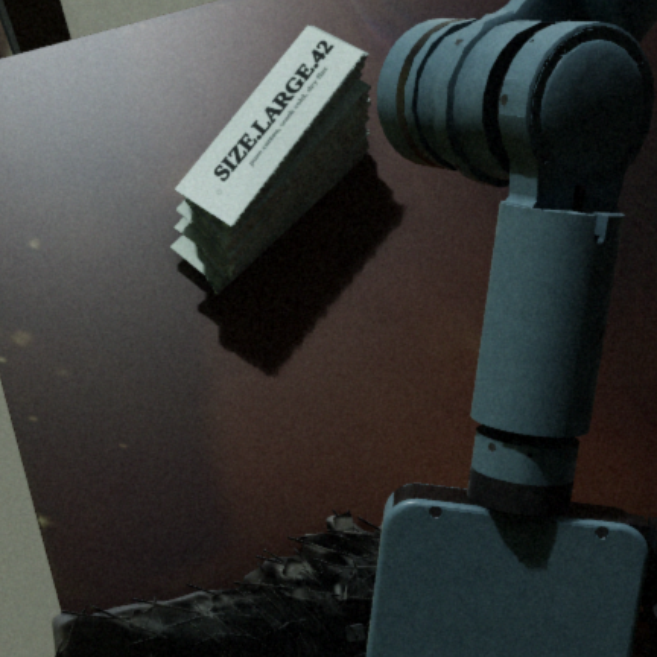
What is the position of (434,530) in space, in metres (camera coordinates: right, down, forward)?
(0.043, 0.082, 0.591)

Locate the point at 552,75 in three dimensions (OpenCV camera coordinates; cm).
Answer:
(8.2, -9.2, 55.5)

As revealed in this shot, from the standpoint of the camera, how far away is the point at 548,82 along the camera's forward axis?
21.85 inches

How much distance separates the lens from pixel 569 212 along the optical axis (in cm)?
56.6

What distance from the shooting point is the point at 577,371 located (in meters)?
0.572

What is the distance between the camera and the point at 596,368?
581mm

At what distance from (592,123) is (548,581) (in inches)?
7.15

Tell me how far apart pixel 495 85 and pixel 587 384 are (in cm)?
12.1

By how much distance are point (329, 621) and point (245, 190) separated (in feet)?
0.779

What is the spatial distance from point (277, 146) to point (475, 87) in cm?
24.0

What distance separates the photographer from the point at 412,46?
2.055 ft

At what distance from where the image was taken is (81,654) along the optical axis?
770 millimetres

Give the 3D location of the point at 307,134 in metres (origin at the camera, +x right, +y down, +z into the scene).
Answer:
(-0.012, -0.106, 0.816)

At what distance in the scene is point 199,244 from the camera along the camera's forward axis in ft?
2.691

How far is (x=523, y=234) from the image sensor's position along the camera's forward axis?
566 mm

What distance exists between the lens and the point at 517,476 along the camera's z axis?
579 millimetres

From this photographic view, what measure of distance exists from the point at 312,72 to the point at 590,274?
0.300 meters
